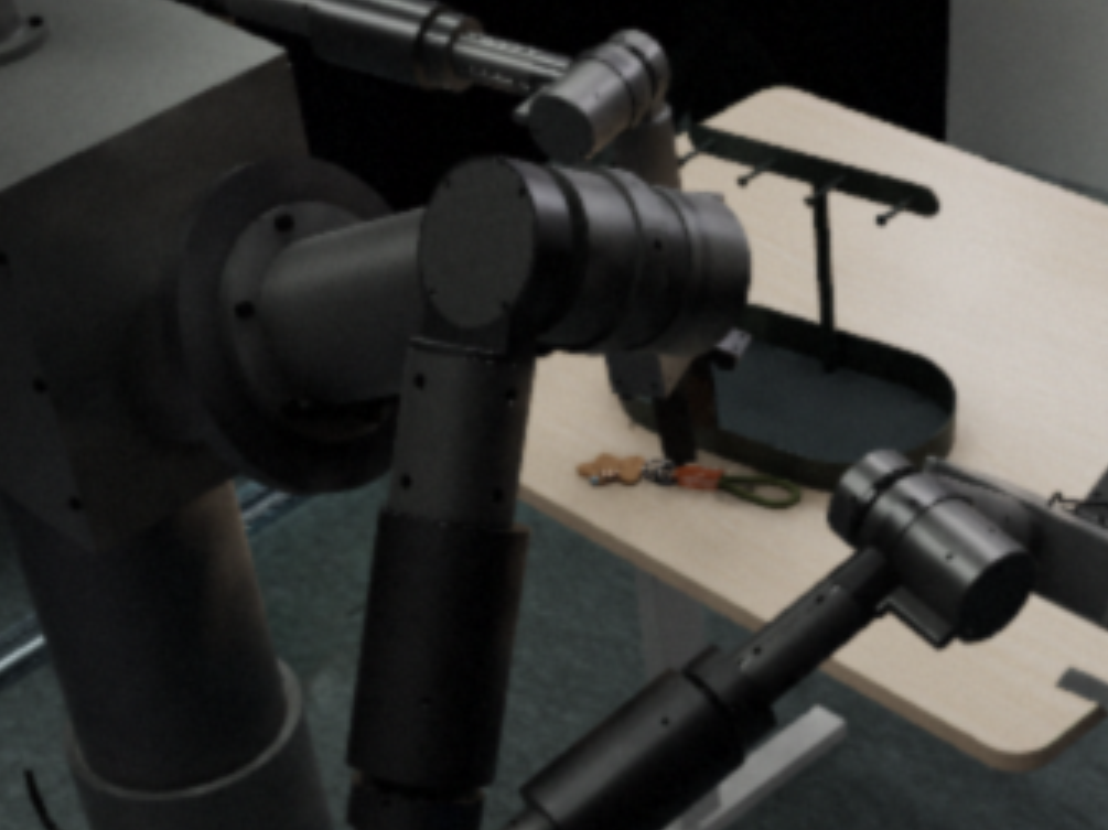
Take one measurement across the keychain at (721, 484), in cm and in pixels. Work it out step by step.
True size ~ 17.9 cm
Edges: (579, 465), (800, 495)
Size in the image = sqrt((800 - 579)**2 + (495 - 465)**2) = 223 px
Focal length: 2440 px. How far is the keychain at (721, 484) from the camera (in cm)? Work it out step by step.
Distance from the camera = focal length * true size / size in the image = 2440 * 17.9 / 223 = 195.9 cm
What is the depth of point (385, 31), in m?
1.70
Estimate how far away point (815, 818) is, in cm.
267.1
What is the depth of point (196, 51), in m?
1.24
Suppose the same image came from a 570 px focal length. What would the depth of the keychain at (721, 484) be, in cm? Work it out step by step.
Distance from the camera = focal length * true size / size in the image = 570 * 17.9 / 223 = 45.8 cm
